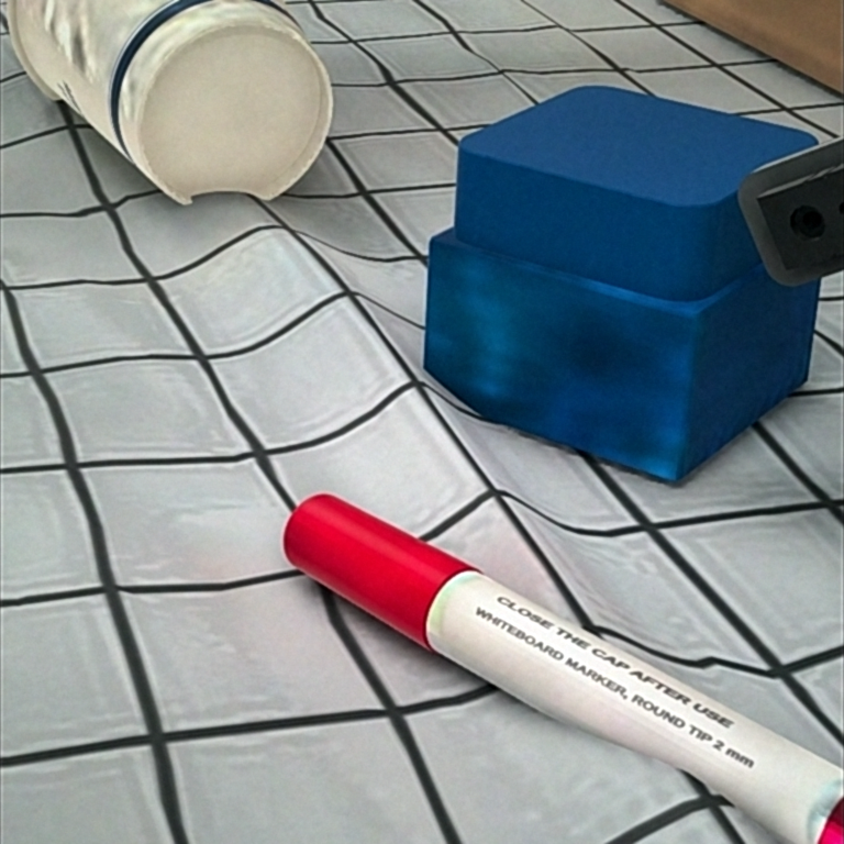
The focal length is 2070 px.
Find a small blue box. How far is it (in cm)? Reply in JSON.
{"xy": [591, 293], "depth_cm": 41.3}
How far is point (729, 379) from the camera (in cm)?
42.5
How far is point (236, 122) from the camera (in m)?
0.535
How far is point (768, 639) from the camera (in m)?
0.370
